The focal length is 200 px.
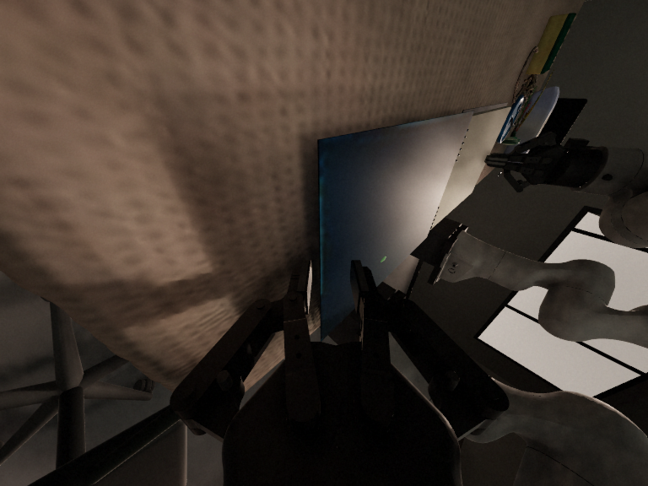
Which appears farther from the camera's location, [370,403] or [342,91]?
[342,91]

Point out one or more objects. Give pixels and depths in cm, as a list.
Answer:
- dark blue spiral notebook [365,178]: 15.7 cm

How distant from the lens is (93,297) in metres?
0.090

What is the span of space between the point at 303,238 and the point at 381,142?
94 mm

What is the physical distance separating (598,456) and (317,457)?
0.477m

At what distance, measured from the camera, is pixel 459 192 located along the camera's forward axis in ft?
1.477

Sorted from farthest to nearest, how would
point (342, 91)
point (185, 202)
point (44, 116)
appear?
point (342, 91) → point (185, 202) → point (44, 116)

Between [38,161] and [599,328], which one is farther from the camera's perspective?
[599,328]

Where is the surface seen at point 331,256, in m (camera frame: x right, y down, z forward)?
(0.006, 0.011, 0.170)

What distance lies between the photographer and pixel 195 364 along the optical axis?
0.146 m

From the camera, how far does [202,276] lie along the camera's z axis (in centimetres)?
12.1

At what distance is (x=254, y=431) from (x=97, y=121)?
0.392ft

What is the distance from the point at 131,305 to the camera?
101 mm

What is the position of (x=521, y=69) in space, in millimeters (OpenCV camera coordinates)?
(398, -350, 413)

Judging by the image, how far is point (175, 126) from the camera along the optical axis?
84 millimetres

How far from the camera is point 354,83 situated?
0.138 meters

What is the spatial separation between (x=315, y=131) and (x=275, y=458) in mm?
157

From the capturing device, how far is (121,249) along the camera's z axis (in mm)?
89
